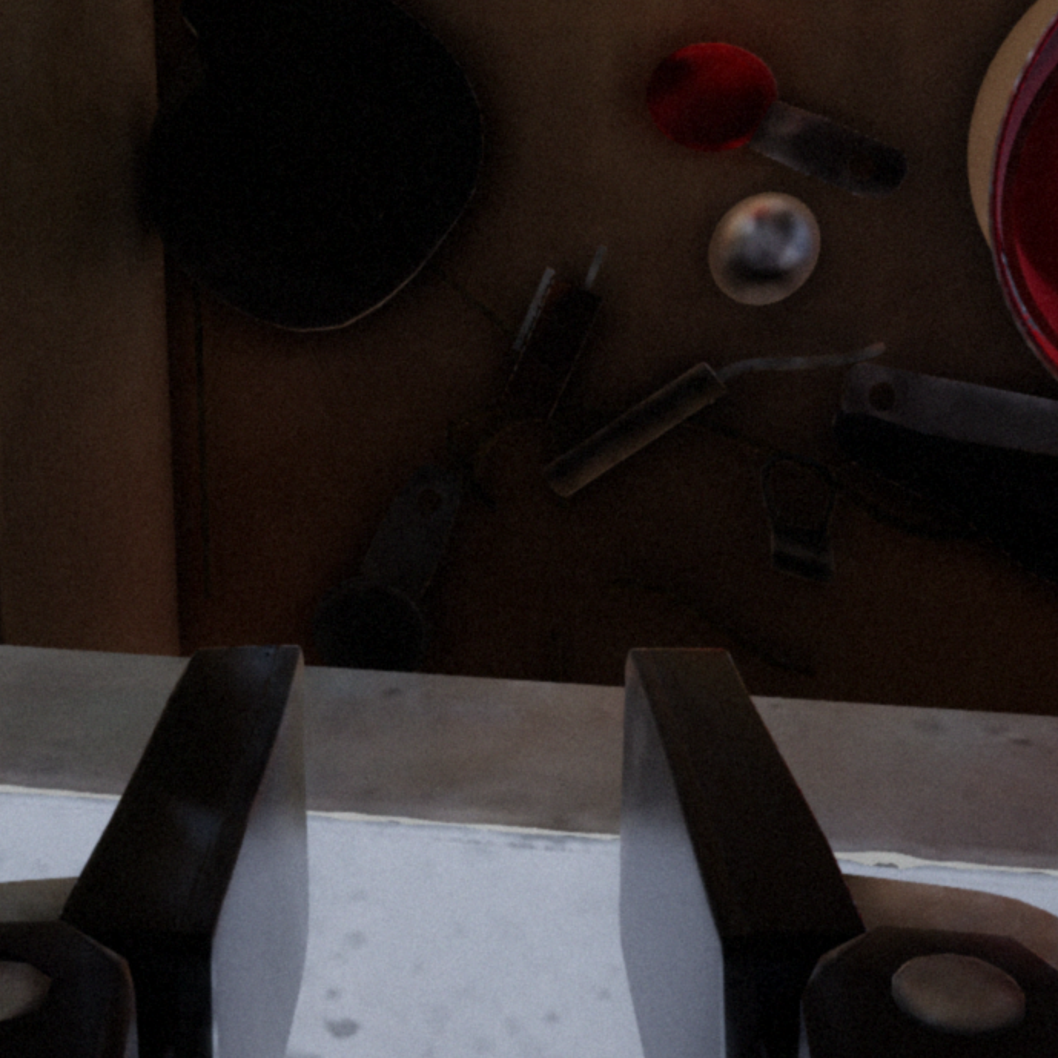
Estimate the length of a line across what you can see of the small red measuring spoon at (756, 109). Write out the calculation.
Physical size ~ 4.9 cm
Opposite edges: (649, 79), (901, 151)
Size in pixels = sqrt((901 - 649)**2 + (151 - 79)**2) = 262 px
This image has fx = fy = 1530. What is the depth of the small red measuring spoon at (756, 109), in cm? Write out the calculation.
Distance = focal length * physical size / size in pixels = 1530 * 4.9 / 262 = 28.6 cm
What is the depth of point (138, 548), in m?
0.30
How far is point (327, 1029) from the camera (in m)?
0.17
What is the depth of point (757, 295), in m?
0.29
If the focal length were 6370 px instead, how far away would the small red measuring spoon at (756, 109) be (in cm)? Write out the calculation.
Distance = focal length * physical size / size in pixels = 6370 * 4.9 / 262 = 119.1 cm
